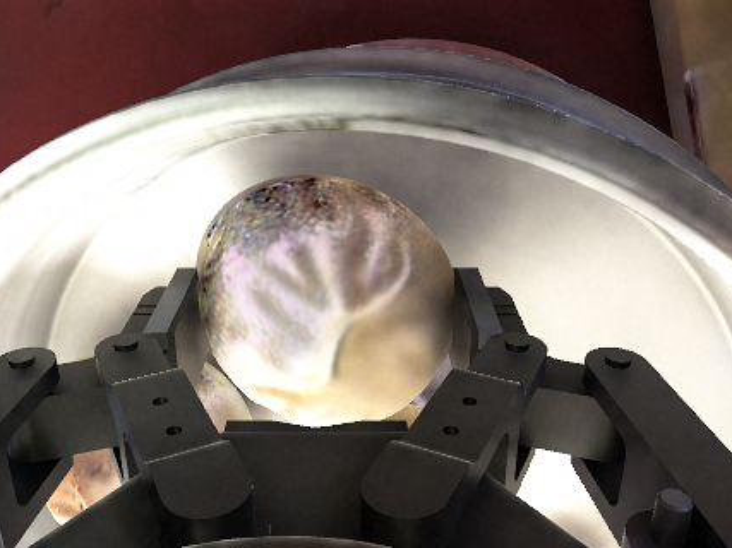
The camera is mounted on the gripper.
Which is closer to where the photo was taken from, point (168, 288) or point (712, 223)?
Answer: Point (712, 223)
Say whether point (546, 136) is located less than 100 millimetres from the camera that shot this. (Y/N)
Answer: N
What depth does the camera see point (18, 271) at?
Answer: About 198 millimetres
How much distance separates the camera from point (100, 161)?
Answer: About 156 millimetres
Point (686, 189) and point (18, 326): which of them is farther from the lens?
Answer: Point (18, 326)
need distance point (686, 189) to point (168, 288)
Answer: About 112 millimetres
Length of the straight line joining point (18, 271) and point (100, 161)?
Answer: About 59 millimetres
